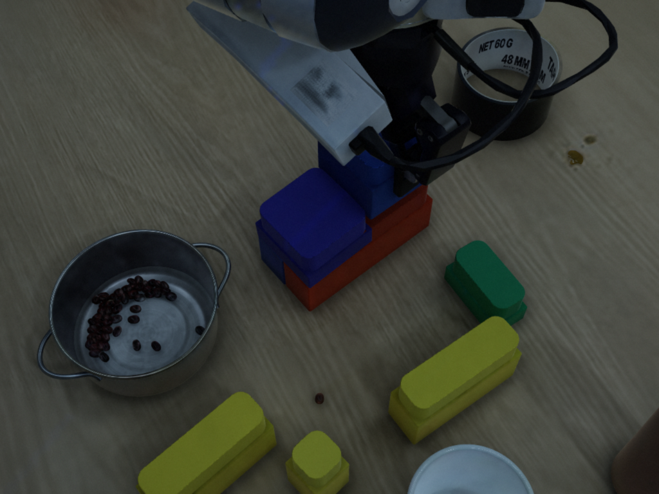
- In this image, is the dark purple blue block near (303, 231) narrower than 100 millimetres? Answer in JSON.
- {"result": true}
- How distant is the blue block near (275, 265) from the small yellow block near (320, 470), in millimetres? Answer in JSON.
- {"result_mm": 183}
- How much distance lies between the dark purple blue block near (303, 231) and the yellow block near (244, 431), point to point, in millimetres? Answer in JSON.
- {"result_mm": 149}
